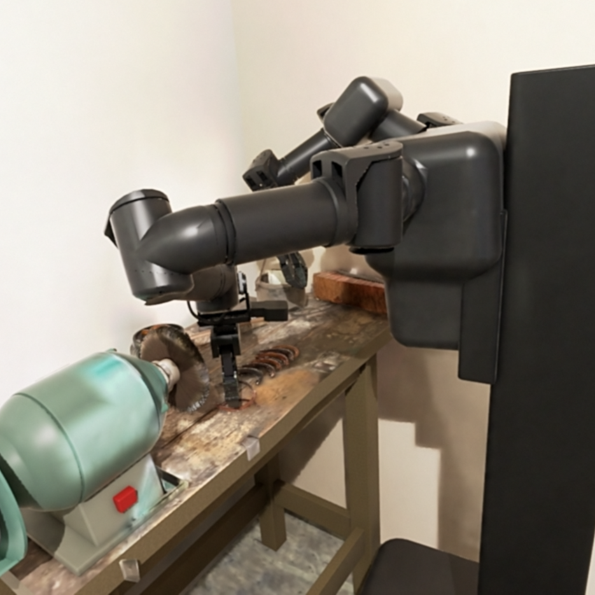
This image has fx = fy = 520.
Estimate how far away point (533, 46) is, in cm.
114.3
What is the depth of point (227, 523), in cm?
168.6
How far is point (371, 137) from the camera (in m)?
0.885
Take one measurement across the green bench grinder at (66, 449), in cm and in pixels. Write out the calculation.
True size ≈ 26.6 cm
Edge pixels: (36, 381), (111, 551)
Size in the image = √((111 - 36)² + (551 - 381)²) = 186 px
